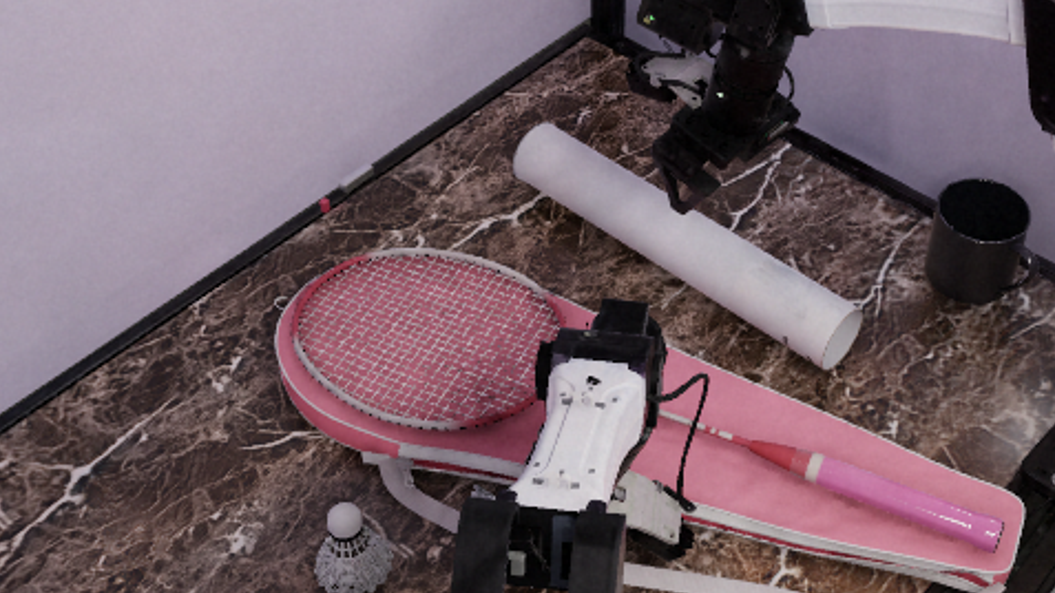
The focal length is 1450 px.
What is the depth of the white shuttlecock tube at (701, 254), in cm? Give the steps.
Real size ~ 39.2 cm
Edge pixels: (519, 146), (851, 344)
Size in the image = sqrt((851 - 519)**2 + (344 - 146)**2) = 387 px
Depth = focal length * real size / size in the image = 1450 * 39.2 / 387 = 146.9 cm
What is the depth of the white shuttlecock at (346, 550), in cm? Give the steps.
Real size ~ 5.9 cm
Edge pixels: (322, 544), (391, 562)
Size in the image = sqrt((391 - 322)**2 + (562 - 544)**2) = 71 px
Depth = focal length * real size / size in the image = 1450 * 5.9 / 71 = 120.5 cm
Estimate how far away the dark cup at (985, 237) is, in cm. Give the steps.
Real size ~ 12.3 cm
Edge pixels: (975, 305), (995, 181)
Size in the image = sqrt((995 - 975)**2 + (305 - 181)**2) = 126 px
Depth = focal length * real size / size in the image = 1450 * 12.3 / 126 = 141.5 cm
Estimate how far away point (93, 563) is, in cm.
117.4
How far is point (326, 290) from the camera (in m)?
1.358
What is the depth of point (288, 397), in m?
1.304
